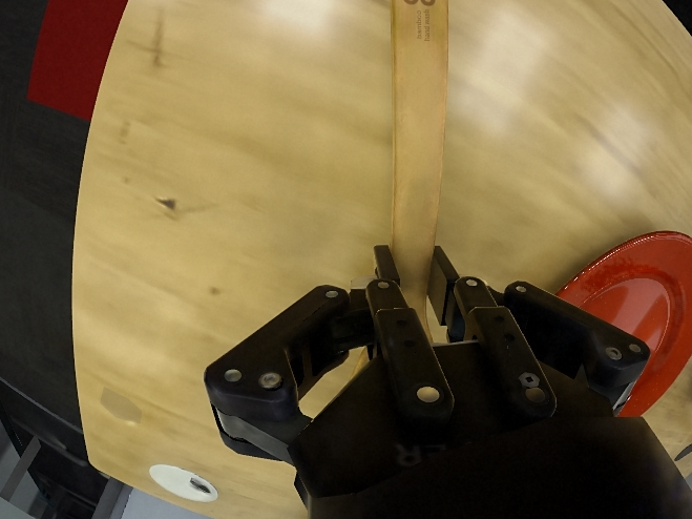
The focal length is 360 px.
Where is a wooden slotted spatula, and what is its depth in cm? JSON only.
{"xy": [415, 158], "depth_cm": 13.9}
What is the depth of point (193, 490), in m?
0.359
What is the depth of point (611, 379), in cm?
7.8
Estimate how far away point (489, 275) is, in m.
0.231
